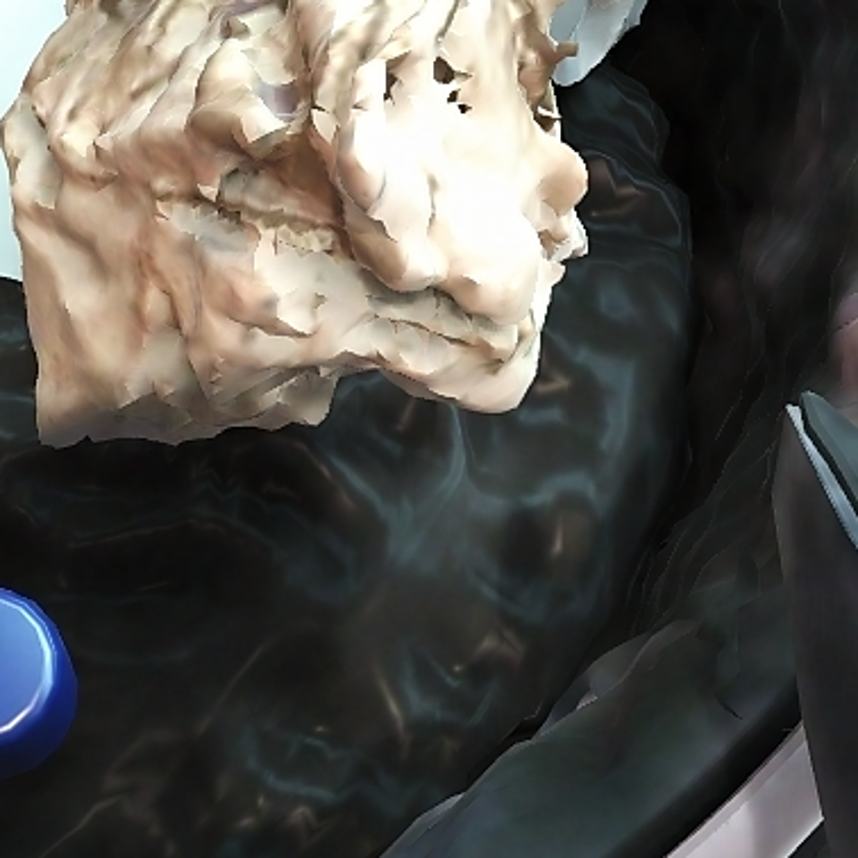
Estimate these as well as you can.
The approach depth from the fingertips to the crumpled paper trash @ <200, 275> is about 0.023 m.
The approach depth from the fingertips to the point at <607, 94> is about 0.121 m.
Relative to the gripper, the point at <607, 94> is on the right.
